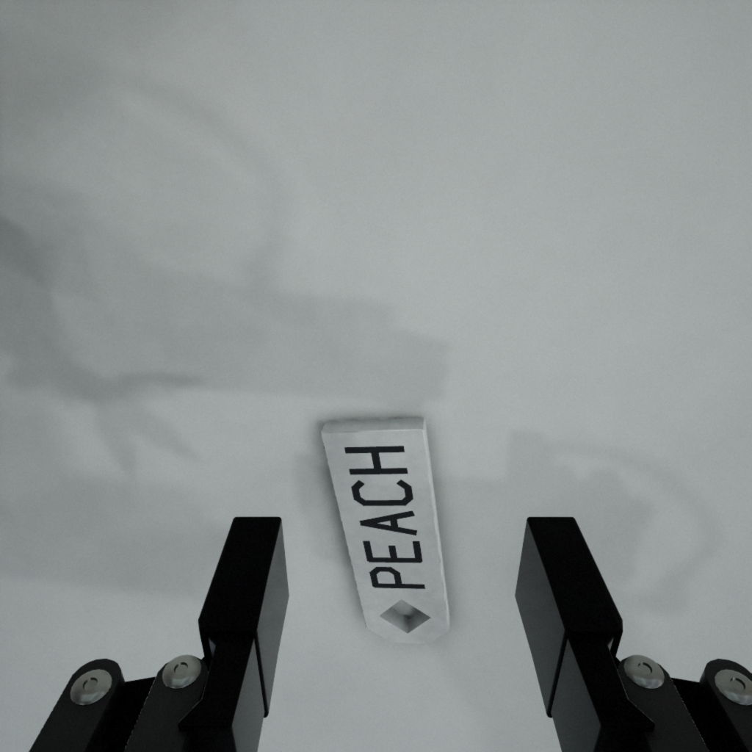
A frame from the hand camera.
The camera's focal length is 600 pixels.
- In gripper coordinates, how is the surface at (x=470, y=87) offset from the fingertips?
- right by 1.3 centimeters, up by 6.7 centimeters, forward by 5.3 centimeters
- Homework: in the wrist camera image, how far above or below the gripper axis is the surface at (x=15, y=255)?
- up by 3.0 centimeters
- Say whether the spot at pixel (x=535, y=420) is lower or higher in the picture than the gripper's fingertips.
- higher
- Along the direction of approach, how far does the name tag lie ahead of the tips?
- about 5.5 centimeters
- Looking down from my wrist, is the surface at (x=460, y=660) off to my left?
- no
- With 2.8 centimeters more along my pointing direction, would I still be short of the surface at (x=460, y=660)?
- yes
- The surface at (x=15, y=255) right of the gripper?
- no
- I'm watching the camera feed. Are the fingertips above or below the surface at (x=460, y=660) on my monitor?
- above
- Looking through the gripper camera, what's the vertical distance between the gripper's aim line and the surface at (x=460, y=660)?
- down by 10.5 centimeters
